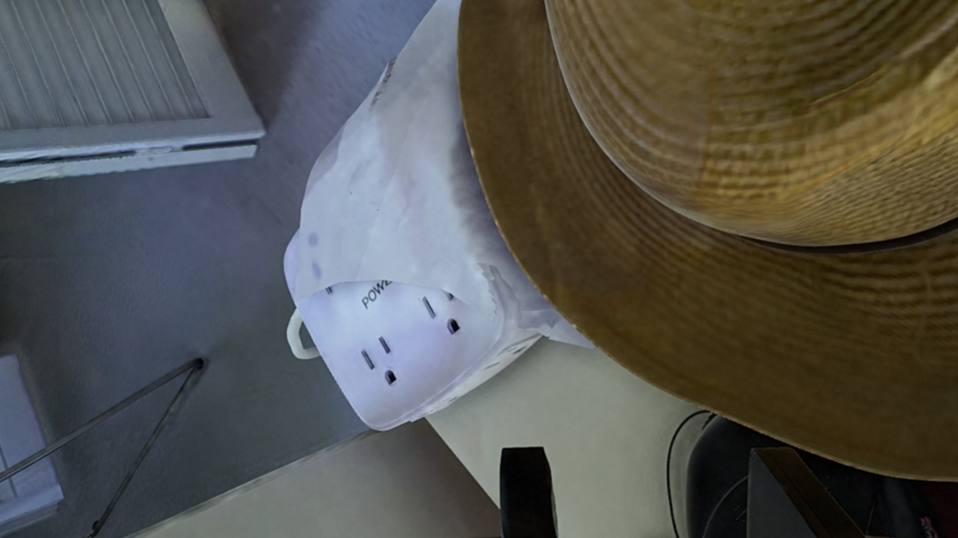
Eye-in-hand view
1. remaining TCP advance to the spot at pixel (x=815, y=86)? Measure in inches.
Approx. 2.5in.
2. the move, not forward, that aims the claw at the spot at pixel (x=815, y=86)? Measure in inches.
1.8in to the right, 2.6in up.
